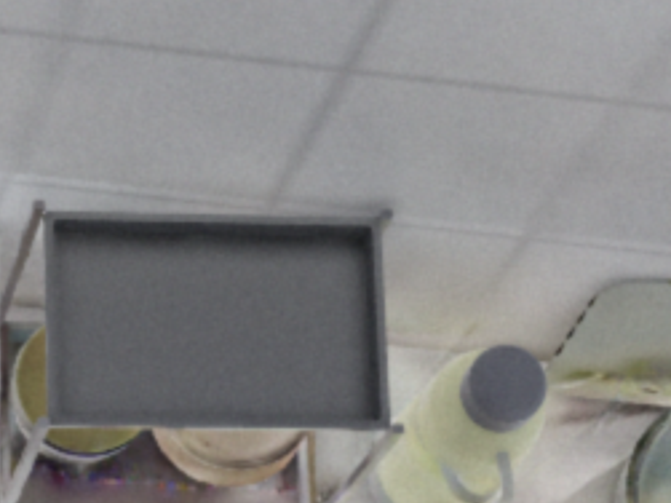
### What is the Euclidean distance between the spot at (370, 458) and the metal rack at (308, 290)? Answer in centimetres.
Somewhere around 20 centimetres.

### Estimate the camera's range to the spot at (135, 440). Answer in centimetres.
Approximately 482 centimetres.

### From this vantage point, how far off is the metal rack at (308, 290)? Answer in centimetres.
Roughly 448 centimetres.

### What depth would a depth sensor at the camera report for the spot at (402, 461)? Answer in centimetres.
Its depth is about 479 centimetres.

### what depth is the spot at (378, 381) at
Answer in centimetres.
About 443 centimetres.

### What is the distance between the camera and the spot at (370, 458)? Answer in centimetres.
Looks like 450 centimetres.

